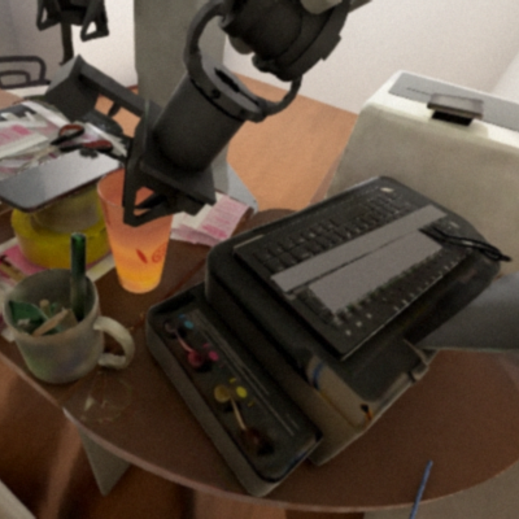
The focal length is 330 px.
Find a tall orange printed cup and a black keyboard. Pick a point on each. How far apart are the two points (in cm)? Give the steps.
Tall orange printed cup: at (132, 244), depth: about 36.5 cm
Black keyboard: at (302, 243), depth: about 36.6 cm
Offset in the image plane: about 18.8 cm
Depth offset = 36.6 - 36.5 = 0.1 cm
Total distance = sqrt(offset in the image plane^2 + depth offset^2) = sqrt(18.8^2 + 0.1^2) = 18.8 cm
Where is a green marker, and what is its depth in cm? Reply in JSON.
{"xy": [75, 249], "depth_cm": 31.1}
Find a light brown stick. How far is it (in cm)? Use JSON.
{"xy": [68, 321], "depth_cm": 33.1}
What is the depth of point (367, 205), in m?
0.444
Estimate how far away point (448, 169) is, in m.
0.543
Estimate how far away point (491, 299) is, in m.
0.343
